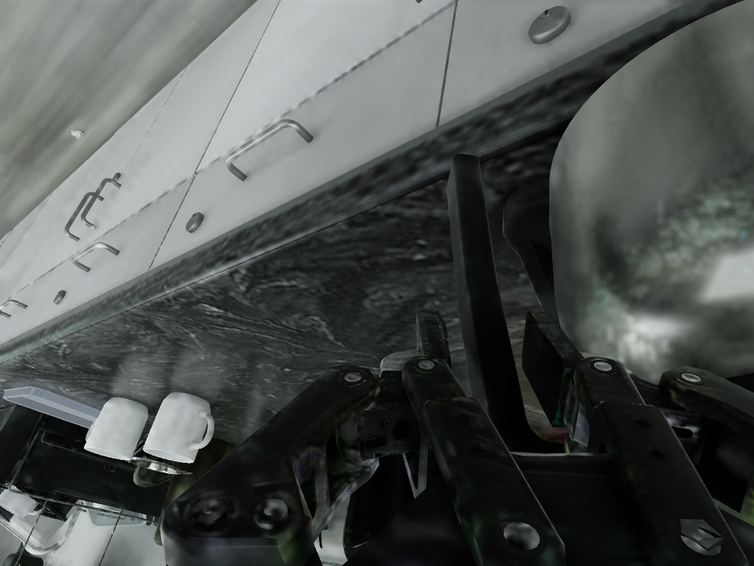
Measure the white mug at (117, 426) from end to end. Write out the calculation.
Real size ≈ 11.5 cm
Edges: (105, 456), (128, 399)
Size in pixels = √((128 - 105)² + (456 - 399)²) = 61 px
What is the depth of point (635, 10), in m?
0.258
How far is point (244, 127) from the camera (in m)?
0.607
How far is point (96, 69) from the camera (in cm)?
137.5
